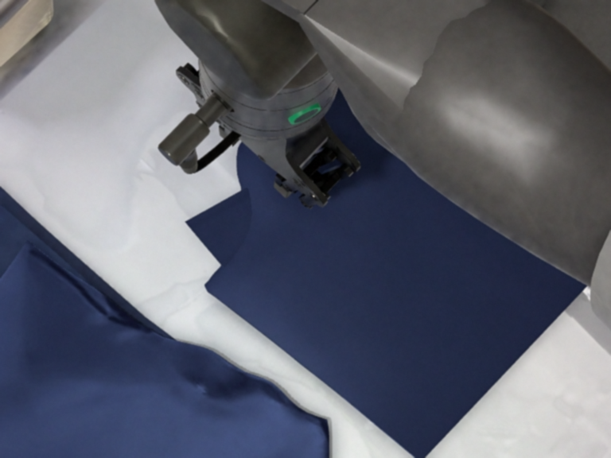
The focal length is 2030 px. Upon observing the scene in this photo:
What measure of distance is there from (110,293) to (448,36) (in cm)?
37.5

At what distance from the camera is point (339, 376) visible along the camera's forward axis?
96.6 cm

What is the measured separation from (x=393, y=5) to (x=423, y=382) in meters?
0.357

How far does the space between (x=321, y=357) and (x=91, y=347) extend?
4.31 inches

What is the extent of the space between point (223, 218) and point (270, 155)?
0.293 feet

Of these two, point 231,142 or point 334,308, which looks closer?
point 231,142

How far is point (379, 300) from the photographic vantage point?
38.27 inches

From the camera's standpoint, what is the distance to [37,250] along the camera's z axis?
97.3 cm

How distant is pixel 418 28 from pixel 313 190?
0.259 m

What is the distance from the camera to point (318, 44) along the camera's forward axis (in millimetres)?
648

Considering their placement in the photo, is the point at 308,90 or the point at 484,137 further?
the point at 308,90

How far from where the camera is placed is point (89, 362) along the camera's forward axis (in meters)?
0.965

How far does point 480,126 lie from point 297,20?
70mm

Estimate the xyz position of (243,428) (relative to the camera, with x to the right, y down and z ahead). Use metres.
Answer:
(-0.029, 0.095, 0.961)

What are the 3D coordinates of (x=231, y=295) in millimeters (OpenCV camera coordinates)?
(-36, 32, 971)

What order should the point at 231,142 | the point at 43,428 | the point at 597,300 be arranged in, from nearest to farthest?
the point at 597,300 → the point at 231,142 → the point at 43,428

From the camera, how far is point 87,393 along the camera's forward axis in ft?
3.158

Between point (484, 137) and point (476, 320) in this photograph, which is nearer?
point (484, 137)

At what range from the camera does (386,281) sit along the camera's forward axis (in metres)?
0.973

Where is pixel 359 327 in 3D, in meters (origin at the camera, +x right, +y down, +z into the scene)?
(0.026, 0.047, 0.970)

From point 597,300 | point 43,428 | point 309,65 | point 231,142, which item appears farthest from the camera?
point 43,428

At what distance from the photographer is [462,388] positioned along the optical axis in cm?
96.8

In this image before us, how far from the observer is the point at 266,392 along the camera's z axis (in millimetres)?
965
